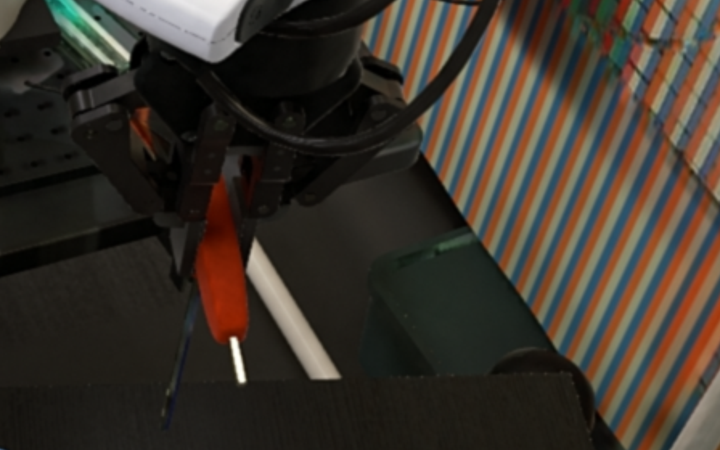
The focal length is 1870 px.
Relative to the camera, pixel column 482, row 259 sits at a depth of 7.7 feet.
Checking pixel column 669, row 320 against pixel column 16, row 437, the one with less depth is pixel column 16, row 437.
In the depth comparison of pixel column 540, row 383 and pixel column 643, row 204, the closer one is pixel column 540, row 383.
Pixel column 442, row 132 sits 7.7 feet from the camera.
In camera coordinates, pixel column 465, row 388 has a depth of 3.8 feet.
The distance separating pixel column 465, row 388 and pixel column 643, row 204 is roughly 3.0 feet.
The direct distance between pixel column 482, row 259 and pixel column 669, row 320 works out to 1.2 feet.
